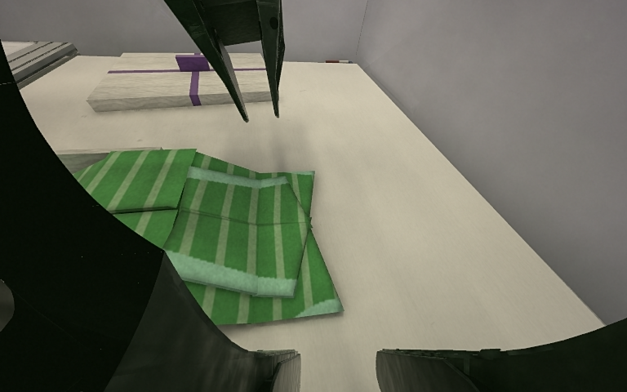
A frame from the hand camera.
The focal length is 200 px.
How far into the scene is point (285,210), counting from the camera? 8.5 inches.
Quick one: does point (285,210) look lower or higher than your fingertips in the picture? Point (285,210) is higher in the picture.
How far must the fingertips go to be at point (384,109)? Looks like 17.5 inches.
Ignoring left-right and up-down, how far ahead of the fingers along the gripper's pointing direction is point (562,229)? Looks like 5.6 inches.
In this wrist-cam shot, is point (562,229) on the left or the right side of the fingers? Right.
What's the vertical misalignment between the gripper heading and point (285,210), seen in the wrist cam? Move 1.2 inches up.
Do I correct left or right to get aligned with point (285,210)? That's left.
